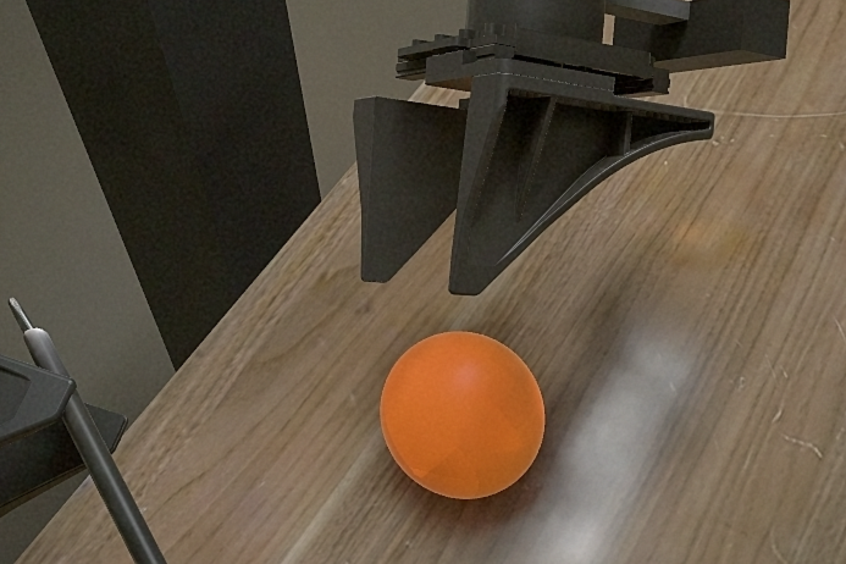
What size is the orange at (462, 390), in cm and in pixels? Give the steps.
Real size ≈ 7.6 cm
Opposite edges: (462, 332), (462, 499)
Size in the image = 499 - 332 = 167 px
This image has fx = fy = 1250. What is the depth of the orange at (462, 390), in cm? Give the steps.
Depth = focal length × real size / size in the image = 1250 × 7.6 / 167 = 56.9 cm
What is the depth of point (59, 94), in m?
1.949
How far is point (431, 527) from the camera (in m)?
0.591
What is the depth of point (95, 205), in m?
1.815
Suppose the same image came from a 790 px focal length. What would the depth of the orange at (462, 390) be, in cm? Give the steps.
Depth = focal length × real size / size in the image = 790 × 7.6 / 167 = 36.0 cm
